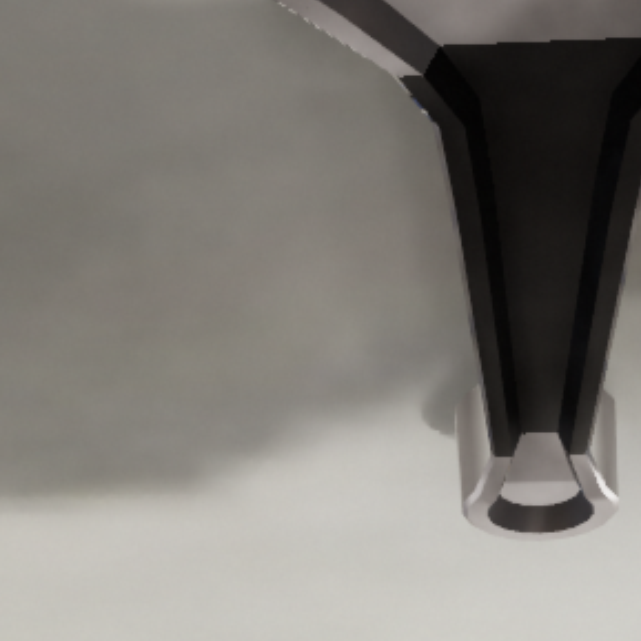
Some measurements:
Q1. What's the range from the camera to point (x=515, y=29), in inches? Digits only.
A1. 5.3

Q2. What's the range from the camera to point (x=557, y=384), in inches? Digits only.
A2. 7.2

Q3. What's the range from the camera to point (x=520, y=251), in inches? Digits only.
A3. 6.4

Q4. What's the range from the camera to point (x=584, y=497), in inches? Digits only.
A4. 7.9

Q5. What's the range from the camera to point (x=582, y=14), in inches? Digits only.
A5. 5.2

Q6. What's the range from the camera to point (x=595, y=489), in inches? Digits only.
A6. 7.7

